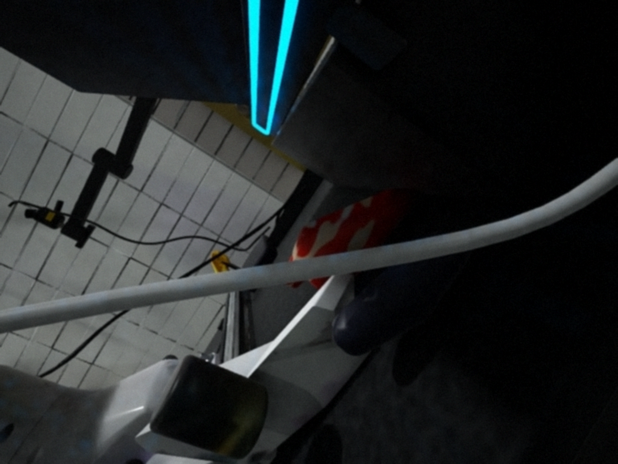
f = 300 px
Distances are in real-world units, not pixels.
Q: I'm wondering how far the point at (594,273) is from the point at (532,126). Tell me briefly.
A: Approximately 71 mm.
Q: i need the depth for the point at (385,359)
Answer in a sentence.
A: That's 169 mm.
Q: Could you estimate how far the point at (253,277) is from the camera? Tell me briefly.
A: 65 mm.
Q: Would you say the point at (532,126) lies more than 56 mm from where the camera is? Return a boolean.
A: True
